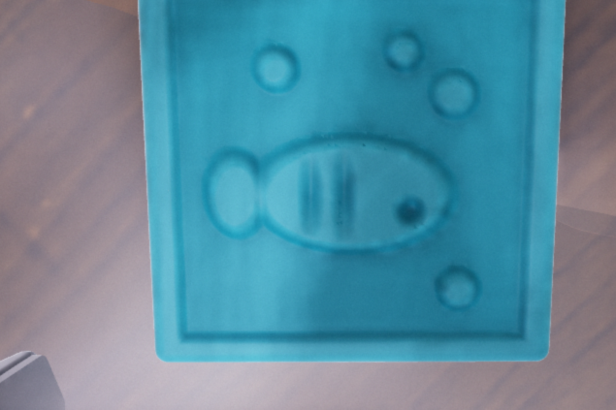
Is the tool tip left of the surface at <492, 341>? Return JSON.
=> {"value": true}
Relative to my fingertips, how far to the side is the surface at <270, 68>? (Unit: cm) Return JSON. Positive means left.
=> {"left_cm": 1.1}
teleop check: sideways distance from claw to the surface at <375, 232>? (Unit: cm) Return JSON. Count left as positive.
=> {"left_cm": -0.2}
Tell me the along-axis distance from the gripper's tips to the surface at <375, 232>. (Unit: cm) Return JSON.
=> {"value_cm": 1.8}
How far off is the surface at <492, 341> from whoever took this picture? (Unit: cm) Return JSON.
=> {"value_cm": 12.1}
